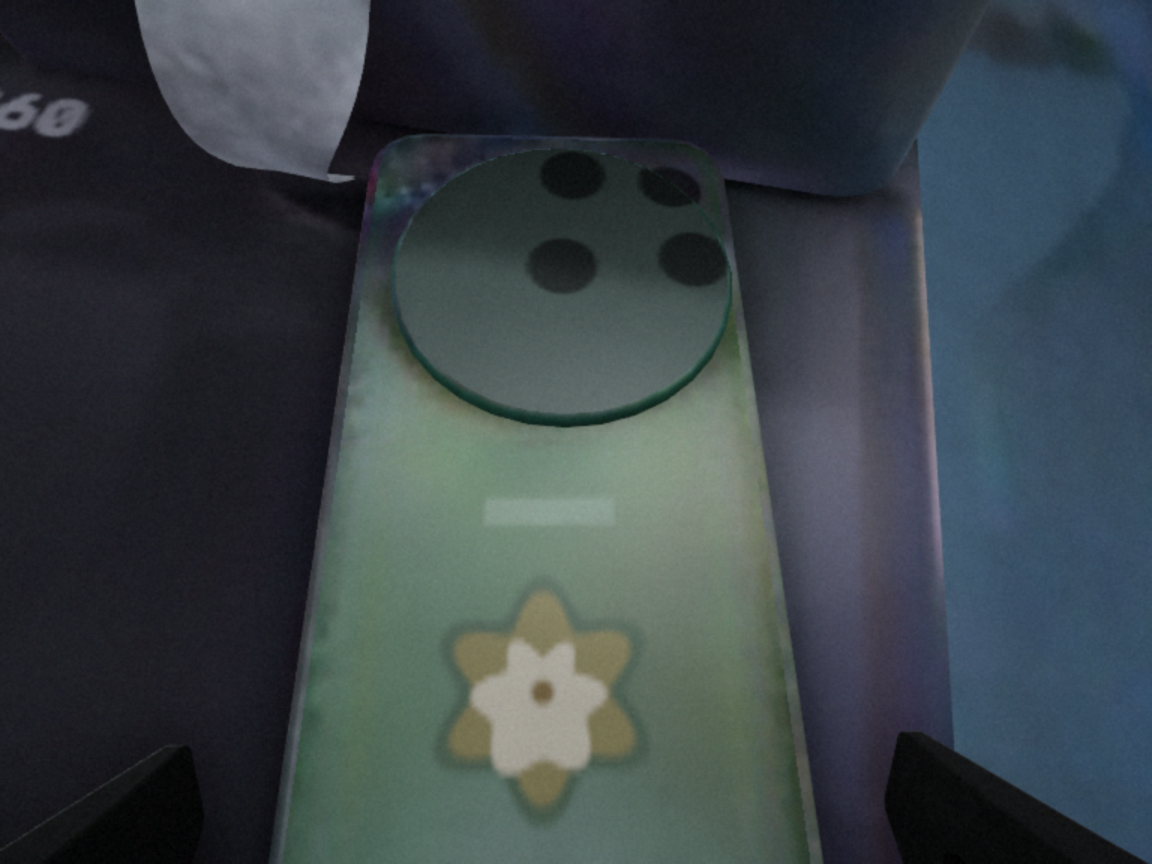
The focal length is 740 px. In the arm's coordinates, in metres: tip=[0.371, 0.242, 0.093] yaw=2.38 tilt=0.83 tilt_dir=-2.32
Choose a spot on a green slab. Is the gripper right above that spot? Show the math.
Green slab: at (521, 654)
Spot straight below the gripper: (551, 776)
Error right in the picture ≈ -0.005 m
Error up in the picture ≈ 0.016 m
Picture right, in the arm's axes = (cos(yaw), sin(yaw)) = (cos(2.38), sin(2.38)) = (-0.724, 0.690)
Picture up, in the arm's axes = (-sin(yaw), cos(yaw)) = (-0.690, -0.724)
Move = error right × picture right + error up × picture up = -0.005 × (-0.724, 0.690) + 0.016 × (-0.690, -0.724) = (-0.007, -0.015) m
Target = tip + move = (0.371, 0.242) + (-0.007, -0.015) = (0.364, 0.227) m
Distance to move = √((-0.007)² + (-0.015)²) = 0.017 m
Lined up (within 0.02 m)? 0.017 < 0.02, so yes
